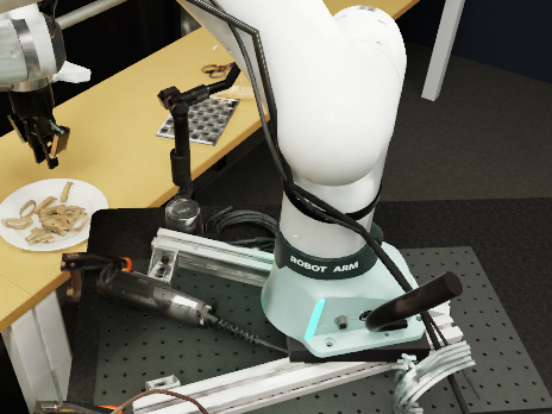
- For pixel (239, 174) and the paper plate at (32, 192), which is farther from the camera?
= pixel (239, 174)
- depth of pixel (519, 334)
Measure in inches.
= 37.3
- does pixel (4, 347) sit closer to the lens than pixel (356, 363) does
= no
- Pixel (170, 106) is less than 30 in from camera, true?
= no
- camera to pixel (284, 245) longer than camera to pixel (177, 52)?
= no
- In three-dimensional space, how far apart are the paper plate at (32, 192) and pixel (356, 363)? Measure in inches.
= 32.9
